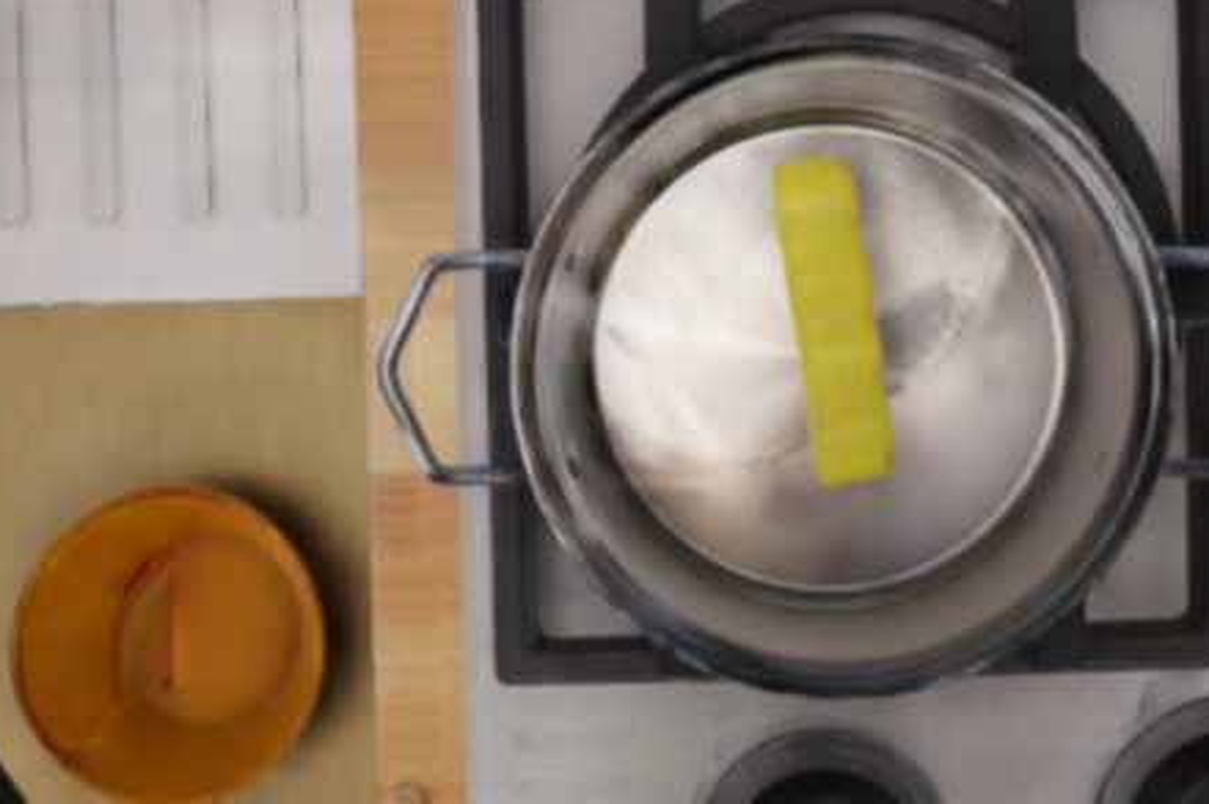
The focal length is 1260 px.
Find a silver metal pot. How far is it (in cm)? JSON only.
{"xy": [943, 139], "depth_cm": 21.3}
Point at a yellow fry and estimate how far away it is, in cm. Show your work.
Pixel: (838, 276)
Edge pixels: (809, 157), (858, 478)
Size in pixels = sqrt((858 - 809)^2 + (478 - 157)^2) = 325 px
Actual size: about 5.2 cm
Distance = focal length * actual size / size in pixels = 1260 * 5.2 / 325 = 20.2 cm
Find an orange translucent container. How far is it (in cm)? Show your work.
Pixel: (172, 579)
Edge pixels: (8, 644), (324, 644)
Size in pixels = 324 - 8 = 316 px
Actual size: about 8.1 cm
Distance = focal length * actual size / size in pixels = 1260 * 8.1 / 316 = 32.3 cm
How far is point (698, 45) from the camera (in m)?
0.217
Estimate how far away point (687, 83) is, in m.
0.187
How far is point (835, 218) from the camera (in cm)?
20.3
